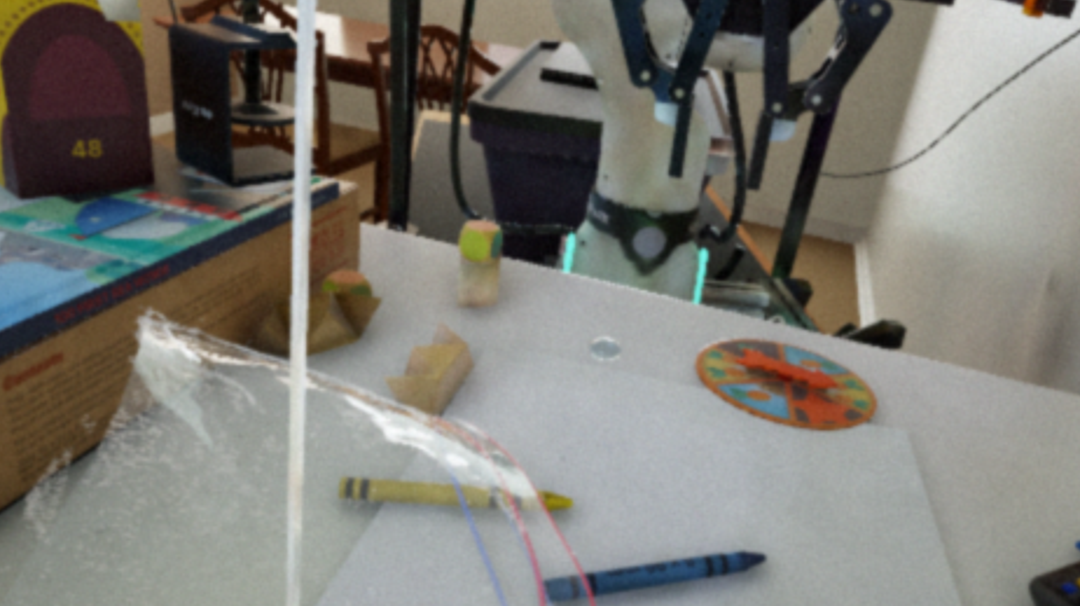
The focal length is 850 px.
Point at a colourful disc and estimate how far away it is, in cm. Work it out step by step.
Location: (791, 396)
Edge pixels: (696, 359), (876, 410)
Apparent span = √((876 − 696)² + (410 − 359)²) = 187 px
Real span ≈ 9.7 cm
Depth = focal length × real span ÷ apparent span = 850 × 9.7 ÷ 187 = 44.1 cm
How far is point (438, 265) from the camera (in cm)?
53.0
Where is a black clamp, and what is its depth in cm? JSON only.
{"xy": [197, 129], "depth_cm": 41.5}
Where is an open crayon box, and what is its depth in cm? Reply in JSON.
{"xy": [68, 22], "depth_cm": 35.2}
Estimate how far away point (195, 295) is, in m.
0.356
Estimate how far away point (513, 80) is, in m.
1.214
